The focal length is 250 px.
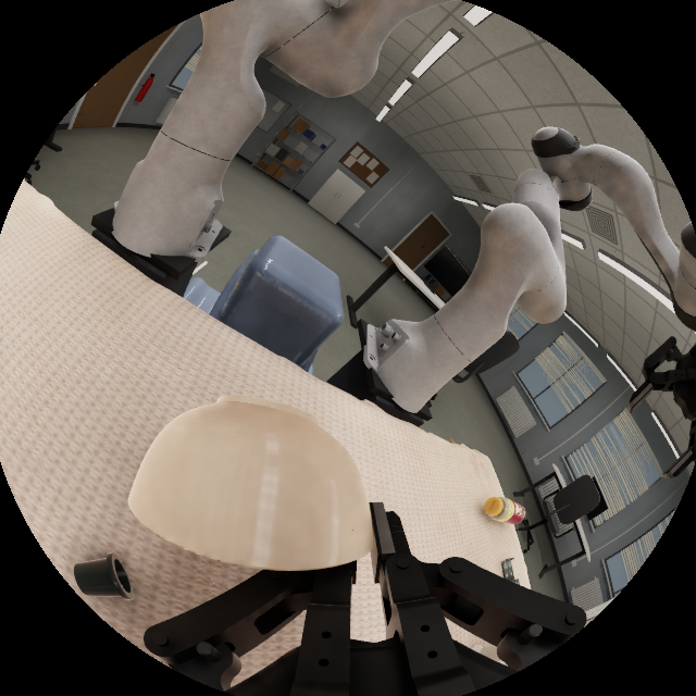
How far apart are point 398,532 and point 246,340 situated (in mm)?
259

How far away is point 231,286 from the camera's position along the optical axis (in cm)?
46.3

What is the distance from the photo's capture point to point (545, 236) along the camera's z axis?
0.262 m

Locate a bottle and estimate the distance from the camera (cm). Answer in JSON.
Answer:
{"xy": [514, 516], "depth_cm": 37.8}

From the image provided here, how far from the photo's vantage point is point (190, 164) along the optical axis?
0.608 feet

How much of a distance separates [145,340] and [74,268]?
133mm

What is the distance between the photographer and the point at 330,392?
0.334m

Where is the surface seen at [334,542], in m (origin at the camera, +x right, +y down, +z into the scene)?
(-0.004, 0.060, 0.062)

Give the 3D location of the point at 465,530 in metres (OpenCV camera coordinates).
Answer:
(0.200, 0.309, 0.316)

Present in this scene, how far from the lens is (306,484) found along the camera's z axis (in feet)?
0.227

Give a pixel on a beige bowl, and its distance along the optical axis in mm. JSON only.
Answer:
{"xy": [224, 465], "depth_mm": 62}

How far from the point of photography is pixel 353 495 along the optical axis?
81 millimetres

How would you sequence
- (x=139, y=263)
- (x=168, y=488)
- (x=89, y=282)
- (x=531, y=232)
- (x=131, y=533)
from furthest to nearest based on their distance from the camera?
1. (x=531, y=232)
2. (x=139, y=263)
3. (x=89, y=282)
4. (x=131, y=533)
5. (x=168, y=488)

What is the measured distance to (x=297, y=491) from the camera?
66 mm

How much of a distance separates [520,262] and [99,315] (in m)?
0.503

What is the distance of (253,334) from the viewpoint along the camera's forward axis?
1.509ft

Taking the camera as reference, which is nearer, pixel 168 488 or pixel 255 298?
pixel 168 488

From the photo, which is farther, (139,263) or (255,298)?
(255,298)

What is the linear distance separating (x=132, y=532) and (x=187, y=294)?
766mm
